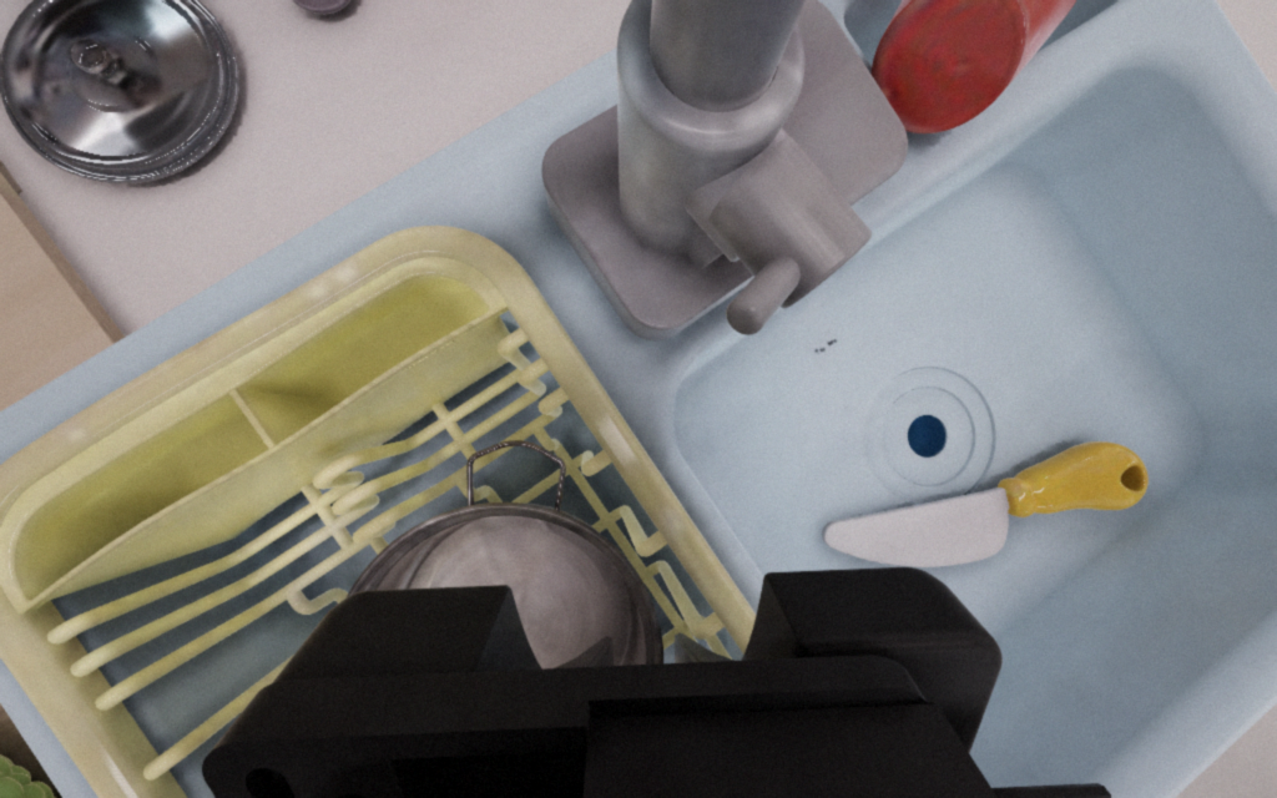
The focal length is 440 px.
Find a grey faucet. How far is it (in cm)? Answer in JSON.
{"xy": [751, 168], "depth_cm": 6.5}
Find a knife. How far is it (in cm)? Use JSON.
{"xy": [1083, 480], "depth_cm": 17.3}
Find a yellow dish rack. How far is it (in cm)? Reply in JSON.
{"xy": [268, 432], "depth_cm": 10.4}
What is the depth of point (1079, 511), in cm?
19.1
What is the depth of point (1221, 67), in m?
0.135
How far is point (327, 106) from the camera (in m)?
0.208
